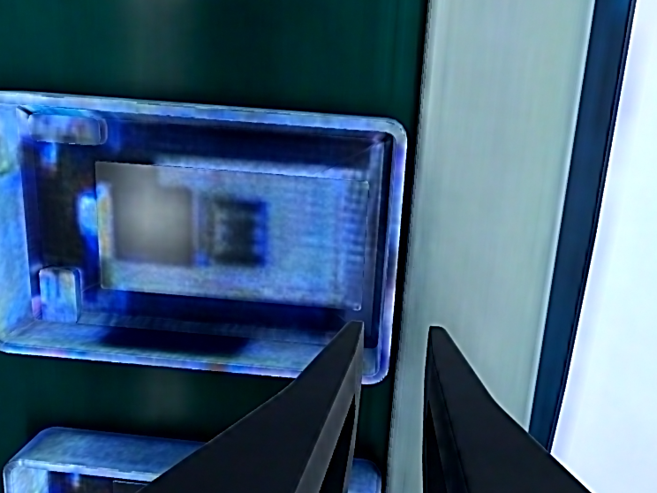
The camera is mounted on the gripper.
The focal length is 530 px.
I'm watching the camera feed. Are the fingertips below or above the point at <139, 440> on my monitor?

In the image, the fingertips are above the point at <139, 440>.

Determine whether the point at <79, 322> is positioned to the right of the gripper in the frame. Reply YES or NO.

NO

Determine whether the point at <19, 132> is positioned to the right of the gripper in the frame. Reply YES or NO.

NO

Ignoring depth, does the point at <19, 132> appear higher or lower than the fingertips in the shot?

In the shot, the point at <19, 132> appears higher than the fingertips.

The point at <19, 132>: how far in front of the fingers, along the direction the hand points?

Looks like 4.9 centimetres.

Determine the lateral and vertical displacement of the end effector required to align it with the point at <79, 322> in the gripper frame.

Move 9.7 centimetres to the left and 2.7 centimetres down.

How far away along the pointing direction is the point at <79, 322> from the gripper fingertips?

About 3.4 centimetres, forward only.

